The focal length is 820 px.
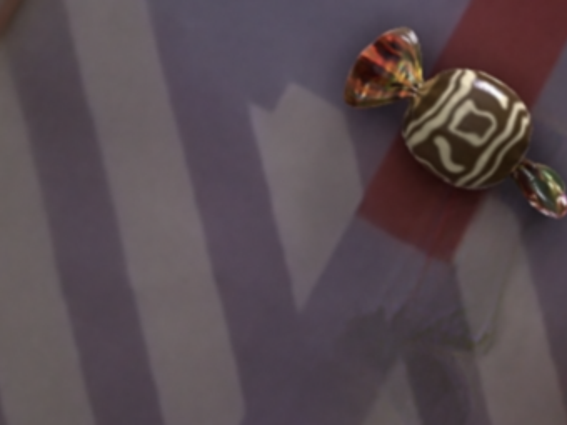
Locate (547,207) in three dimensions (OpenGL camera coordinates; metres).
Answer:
(0.057, 0.001, -0.175)

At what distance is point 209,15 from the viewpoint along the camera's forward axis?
0.192 metres

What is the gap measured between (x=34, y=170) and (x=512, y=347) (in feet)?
0.388

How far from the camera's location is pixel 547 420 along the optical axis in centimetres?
19.0

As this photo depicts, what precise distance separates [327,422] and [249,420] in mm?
18

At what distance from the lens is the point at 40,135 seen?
191 millimetres

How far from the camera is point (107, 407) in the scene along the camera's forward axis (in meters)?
0.189

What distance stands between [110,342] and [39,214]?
3.4 centimetres

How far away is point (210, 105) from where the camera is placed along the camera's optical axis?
19.1cm

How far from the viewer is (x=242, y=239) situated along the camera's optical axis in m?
0.190

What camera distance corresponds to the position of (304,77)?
19.2 centimetres

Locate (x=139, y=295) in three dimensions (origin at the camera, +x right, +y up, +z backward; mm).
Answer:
(-33, -19, -190)

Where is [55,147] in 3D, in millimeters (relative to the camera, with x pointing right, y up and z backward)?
(-52, 15, -191)

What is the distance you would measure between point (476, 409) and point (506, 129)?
0.066 metres

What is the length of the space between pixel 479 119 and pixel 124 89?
0.081 meters

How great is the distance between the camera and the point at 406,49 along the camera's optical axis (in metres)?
0.183

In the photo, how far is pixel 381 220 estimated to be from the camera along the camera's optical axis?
0.191m
